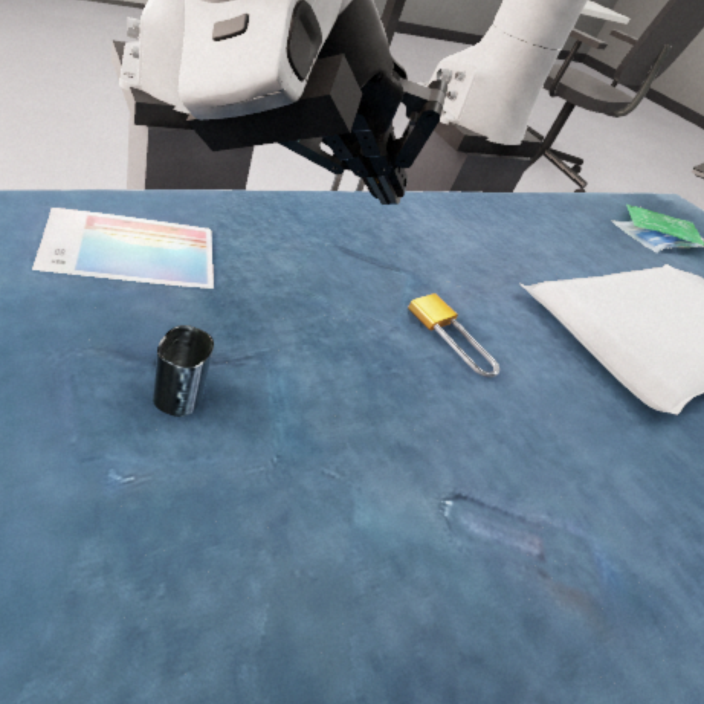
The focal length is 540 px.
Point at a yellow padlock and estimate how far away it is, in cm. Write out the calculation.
Location: (434, 312)
Endpoints: (418, 297), (496, 375)
Span in the image = sqrt((496 - 418)^2 + (375 - 297)^2) = 110 px
Physical span ≈ 10.0 cm
Distance = focal length * physical span / span in the image = 540 * 10.0 / 110 = 49.1 cm
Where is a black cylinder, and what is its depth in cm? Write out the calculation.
Location: (174, 371)
Endpoints: (172, 415), (190, 325)
Span in the image = sqrt((190 - 172)^2 + (415 - 325)^2) = 92 px
Physical span ≈ 6.1 cm
Distance = focal length * physical span / span in the image = 540 * 6.1 / 92 = 35.8 cm
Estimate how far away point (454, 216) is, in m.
0.682
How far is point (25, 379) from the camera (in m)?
0.353
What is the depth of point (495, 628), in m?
0.310
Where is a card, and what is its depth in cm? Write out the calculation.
Location: (116, 249)
Endpoints: (42, 238), (212, 257)
Span in the image = sqrt((212 - 42)^2 + (257 - 238)^2) = 171 px
Physical span ≈ 14.4 cm
Distance = focal length * physical span / span in the image = 540 * 14.4 / 171 = 45.5 cm
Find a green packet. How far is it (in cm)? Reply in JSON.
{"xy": [692, 234], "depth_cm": 78.0}
